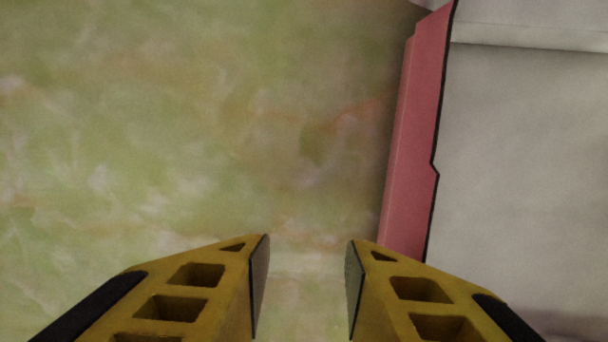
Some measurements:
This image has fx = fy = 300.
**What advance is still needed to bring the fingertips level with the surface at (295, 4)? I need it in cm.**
7.5 centimeters

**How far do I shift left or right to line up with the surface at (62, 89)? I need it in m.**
left by 0.121 meters

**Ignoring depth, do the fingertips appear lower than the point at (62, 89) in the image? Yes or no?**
yes

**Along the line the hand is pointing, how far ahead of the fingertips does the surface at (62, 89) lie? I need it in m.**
0.067 meters

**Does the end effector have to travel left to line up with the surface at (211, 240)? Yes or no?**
yes

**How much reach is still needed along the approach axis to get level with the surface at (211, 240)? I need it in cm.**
3.9 centimeters

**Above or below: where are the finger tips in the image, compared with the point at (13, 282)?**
above

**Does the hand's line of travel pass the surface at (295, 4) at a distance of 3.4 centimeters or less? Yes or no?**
no

